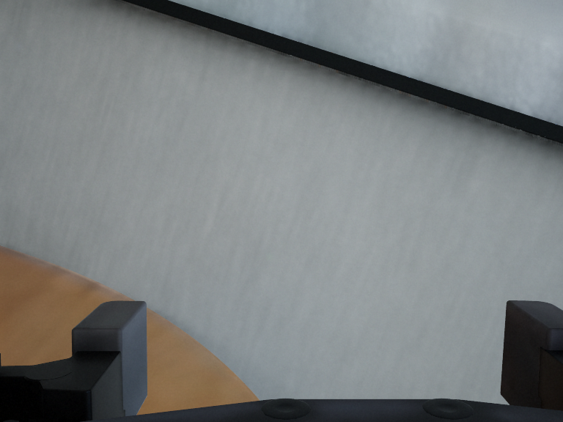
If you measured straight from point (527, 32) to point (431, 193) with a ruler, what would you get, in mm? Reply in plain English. The actual distance between point (527, 32) and point (431, 193) is close to 131 mm.
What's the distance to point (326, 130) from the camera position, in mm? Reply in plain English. The depth of point (326, 130) is 489 mm.
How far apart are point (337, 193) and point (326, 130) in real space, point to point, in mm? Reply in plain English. A string stretched from point (337, 193) to point (326, 130) would measure 51 mm.
